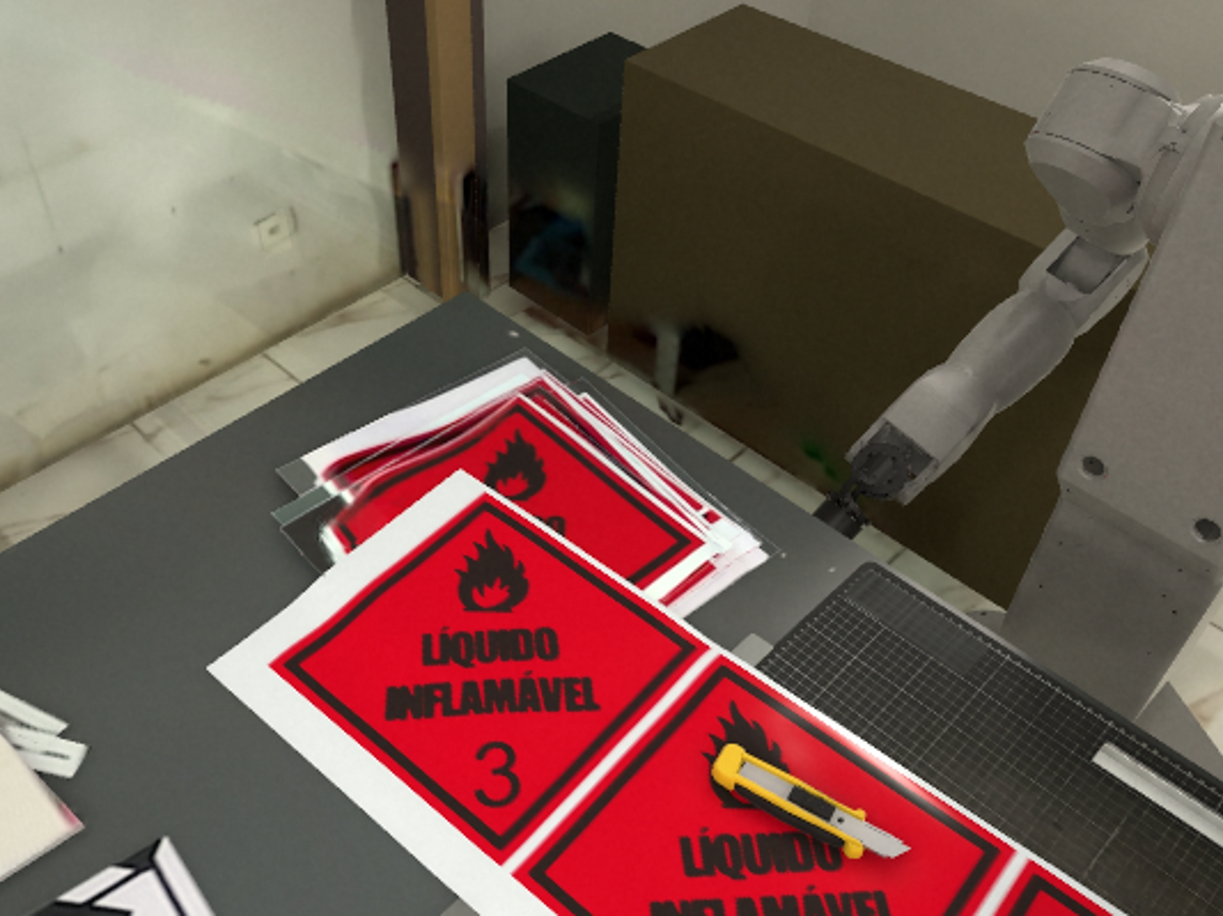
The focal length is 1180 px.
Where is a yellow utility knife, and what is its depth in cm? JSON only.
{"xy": [859, 834], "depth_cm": 96.2}
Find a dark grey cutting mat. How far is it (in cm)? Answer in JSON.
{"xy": [932, 708], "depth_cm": 106.9}
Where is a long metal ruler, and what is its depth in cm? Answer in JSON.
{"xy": [1205, 818], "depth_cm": 98.6}
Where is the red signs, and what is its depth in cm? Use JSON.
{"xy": [542, 464], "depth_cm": 128.0}
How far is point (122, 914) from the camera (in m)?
0.937
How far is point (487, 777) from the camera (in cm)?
102.1
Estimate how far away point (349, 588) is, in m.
1.159
